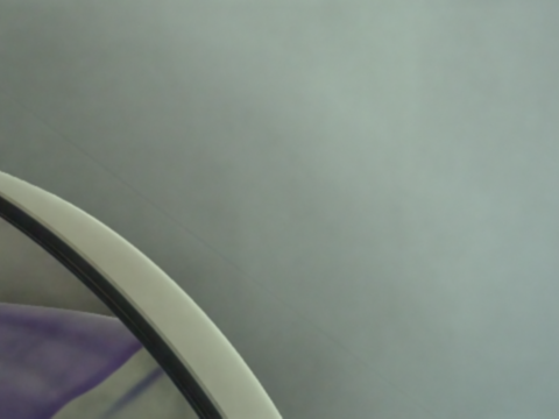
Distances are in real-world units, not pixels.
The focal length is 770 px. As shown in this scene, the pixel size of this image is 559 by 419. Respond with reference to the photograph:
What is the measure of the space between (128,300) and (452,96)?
6.5 cm

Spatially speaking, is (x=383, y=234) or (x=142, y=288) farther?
(x=383, y=234)

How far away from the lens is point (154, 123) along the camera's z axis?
173 millimetres

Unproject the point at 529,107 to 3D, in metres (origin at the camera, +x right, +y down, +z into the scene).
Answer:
(0.042, -0.017, 0.126)

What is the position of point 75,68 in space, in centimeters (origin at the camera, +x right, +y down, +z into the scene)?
(-4.8, -3.3, 18.2)

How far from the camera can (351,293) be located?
15.7 cm

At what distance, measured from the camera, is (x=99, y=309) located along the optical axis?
0.150 metres

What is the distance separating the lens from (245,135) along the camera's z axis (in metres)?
0.160

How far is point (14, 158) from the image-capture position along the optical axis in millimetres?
204

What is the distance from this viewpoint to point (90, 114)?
0.603ft

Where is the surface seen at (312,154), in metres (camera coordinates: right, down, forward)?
(0.007, -0.011, 0.152)

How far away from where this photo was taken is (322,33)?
14.3 centimetres

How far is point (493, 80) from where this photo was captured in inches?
5.04

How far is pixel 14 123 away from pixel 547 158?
0.443 feet

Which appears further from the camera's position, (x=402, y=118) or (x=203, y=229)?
(x=203, y=229)

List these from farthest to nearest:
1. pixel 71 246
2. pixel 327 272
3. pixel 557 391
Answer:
pixel 327 272 > pixel 557 391 > pixel 71 246

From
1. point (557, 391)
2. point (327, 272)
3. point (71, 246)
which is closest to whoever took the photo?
point (71, 246)

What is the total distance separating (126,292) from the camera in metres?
0.112

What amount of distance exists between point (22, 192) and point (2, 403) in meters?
0.033

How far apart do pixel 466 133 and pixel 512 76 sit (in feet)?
0.043

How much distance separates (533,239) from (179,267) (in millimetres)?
85

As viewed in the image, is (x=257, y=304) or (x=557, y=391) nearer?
(x=557, y=391)
